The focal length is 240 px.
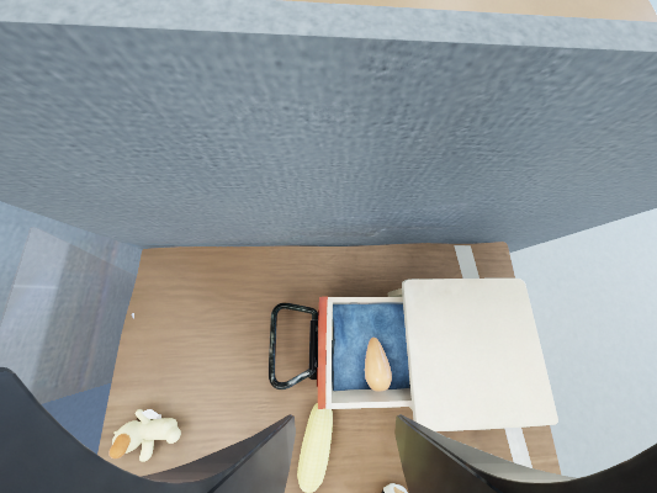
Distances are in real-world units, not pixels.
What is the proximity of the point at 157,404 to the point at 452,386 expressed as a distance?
369mm

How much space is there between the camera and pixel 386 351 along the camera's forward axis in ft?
0.94

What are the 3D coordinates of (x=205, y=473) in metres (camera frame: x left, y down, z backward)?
(0.023, 0.044, -0.047)

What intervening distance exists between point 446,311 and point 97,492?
287 mm

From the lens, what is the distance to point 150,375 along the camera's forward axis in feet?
1.08

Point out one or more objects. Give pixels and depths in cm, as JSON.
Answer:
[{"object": "orange vegetable", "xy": [374, 359], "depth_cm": 26.8}, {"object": "cream drawer cabinet", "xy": [483, 369], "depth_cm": 24.3}, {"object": "yellow corn", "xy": [316, 429], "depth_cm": 28.8}, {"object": "cream plush toy", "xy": [134, 438], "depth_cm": 29.2}]

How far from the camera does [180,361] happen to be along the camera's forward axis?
33.6cm

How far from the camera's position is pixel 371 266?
0.38m

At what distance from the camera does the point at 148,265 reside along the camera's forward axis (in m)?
0.37

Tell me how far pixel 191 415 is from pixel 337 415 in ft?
0.63

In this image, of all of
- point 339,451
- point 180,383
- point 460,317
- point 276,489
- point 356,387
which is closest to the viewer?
point 276,489

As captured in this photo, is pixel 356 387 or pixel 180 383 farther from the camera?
pixel 180 383

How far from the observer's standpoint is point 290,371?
33.3 centimetres

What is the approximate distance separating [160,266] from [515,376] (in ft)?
1.58

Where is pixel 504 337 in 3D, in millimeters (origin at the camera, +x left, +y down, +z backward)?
(-199, 103, -252)

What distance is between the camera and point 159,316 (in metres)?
0.35

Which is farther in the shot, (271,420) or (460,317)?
(271,420)

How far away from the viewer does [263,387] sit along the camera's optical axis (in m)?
0.33
